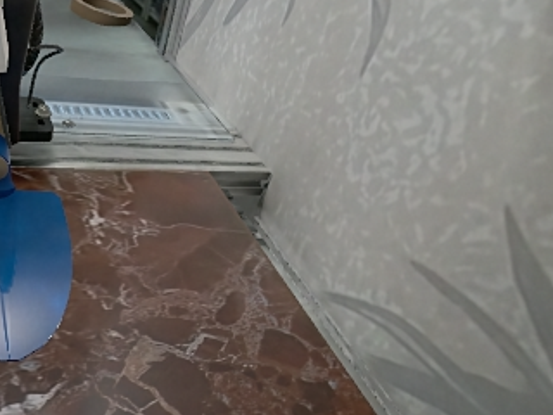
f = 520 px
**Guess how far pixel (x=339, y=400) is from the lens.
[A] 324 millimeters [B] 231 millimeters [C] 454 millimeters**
A

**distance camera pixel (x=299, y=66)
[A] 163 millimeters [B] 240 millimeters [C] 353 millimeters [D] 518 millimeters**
D

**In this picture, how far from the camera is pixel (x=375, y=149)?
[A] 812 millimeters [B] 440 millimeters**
B

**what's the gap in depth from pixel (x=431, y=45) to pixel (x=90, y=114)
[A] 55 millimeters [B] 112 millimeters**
B

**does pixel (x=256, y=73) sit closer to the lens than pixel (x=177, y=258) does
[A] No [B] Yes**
A

